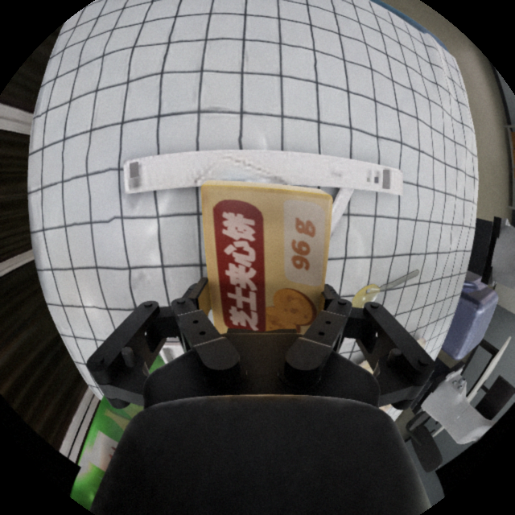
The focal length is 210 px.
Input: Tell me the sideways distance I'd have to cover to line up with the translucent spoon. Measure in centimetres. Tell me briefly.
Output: 11.8 cm right, more or less.
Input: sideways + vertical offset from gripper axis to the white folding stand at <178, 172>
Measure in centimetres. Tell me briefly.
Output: Just 6.7 cm left and 9.0 cm up.
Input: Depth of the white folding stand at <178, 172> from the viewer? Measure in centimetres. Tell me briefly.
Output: Close to 15.2 cm.
